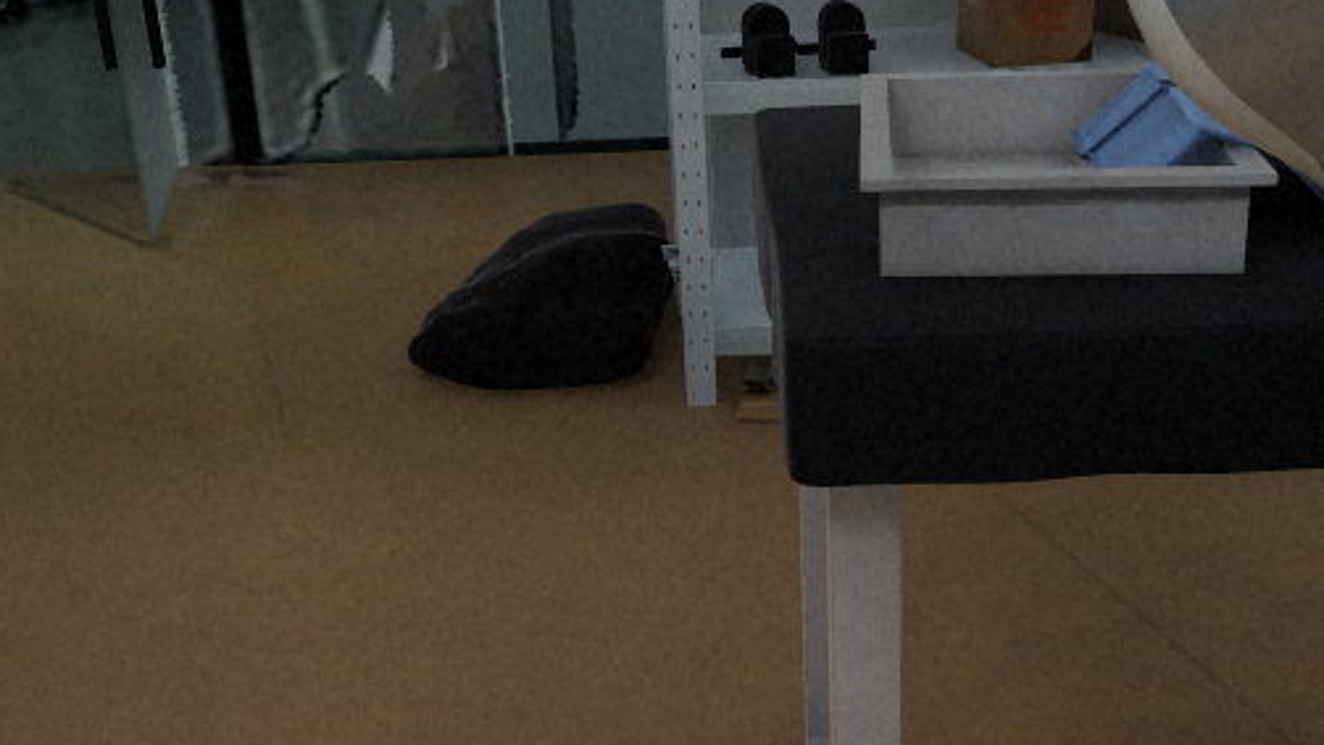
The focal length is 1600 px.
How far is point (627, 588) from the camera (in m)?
2.248
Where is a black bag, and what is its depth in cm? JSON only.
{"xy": [611, 325], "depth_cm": 297.2}
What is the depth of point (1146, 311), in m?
1.037
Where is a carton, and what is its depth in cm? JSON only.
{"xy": [1004, 27], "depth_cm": 264.6}
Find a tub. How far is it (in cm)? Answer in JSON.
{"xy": [933, 156], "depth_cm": 140.8}
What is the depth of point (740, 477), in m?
2.567
